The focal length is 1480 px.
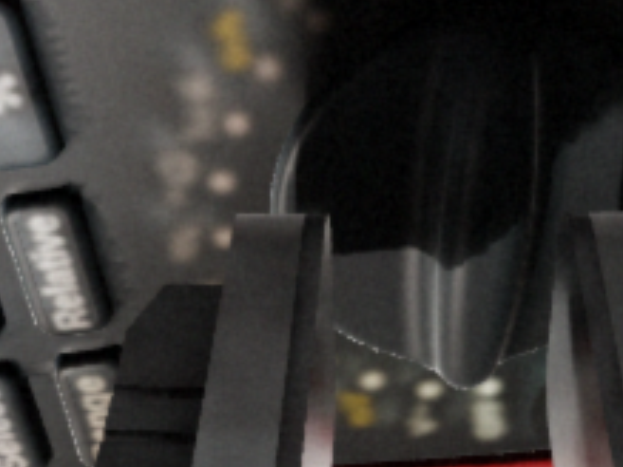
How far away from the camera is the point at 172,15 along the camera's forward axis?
0.379 ft

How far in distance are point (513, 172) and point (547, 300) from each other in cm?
2.0

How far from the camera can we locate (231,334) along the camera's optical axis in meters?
0.098

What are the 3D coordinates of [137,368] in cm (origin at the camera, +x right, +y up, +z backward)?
(-1.2, -0.9, -10.2)

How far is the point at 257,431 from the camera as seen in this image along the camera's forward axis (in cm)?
9.1

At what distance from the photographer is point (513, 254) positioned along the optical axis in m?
0.123

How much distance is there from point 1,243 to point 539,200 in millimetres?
46

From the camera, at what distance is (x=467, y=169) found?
118mm

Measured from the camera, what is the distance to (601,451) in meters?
0.092

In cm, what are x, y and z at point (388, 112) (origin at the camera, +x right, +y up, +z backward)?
(0.6, 1.0, -12.0)

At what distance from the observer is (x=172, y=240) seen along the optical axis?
129mm

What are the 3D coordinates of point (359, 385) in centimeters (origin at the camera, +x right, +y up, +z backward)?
(0.5, -1.5, -14.1)

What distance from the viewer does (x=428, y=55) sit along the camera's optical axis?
0.384 ft

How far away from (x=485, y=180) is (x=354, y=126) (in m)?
0.012

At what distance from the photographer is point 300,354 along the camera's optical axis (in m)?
0.096
